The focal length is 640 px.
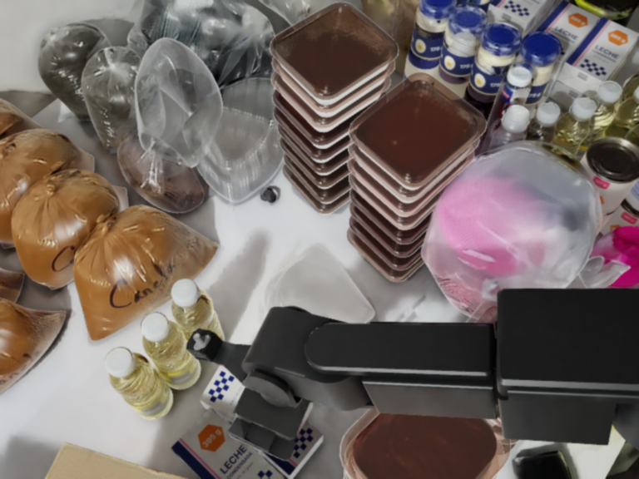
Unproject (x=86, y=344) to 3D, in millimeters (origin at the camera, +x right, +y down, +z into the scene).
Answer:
(-312, 141, 853)

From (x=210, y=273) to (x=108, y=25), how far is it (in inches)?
18.87

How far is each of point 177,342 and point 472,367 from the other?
0.365 metres

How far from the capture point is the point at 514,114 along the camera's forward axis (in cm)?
80.5

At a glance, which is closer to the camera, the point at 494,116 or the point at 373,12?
the point at 494,116

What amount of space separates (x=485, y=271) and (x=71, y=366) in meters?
0.545

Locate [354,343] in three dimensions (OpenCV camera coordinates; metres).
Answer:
(0.028, 0.084, 0.513)

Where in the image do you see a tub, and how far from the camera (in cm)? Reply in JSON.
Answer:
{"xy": [418, 120], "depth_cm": 73.4}

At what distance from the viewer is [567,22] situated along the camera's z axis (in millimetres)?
934

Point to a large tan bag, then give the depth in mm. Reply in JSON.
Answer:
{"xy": [48, 212], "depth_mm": 809}

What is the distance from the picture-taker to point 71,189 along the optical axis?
820 mm

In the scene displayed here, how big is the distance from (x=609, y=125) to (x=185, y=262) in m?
0.636

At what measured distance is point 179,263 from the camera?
84.1 cm

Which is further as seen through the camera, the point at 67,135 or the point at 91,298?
the point at 67,135

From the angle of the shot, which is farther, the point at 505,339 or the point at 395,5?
the point at 395,5

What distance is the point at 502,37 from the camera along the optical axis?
0.855m

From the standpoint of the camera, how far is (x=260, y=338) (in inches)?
21.96

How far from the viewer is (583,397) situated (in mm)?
425

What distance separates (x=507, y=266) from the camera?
725 millimetres
